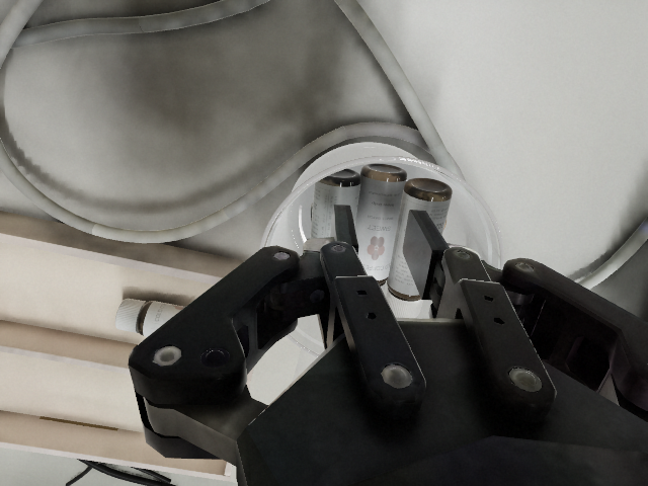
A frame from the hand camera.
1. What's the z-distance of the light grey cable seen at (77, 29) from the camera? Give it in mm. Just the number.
196
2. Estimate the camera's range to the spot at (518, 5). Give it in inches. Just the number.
7.8
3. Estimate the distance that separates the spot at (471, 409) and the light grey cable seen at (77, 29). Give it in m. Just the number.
0.238
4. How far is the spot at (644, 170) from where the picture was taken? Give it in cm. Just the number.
23.6
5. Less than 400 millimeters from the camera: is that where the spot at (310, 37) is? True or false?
True.
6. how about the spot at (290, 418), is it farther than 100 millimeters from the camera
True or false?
False.
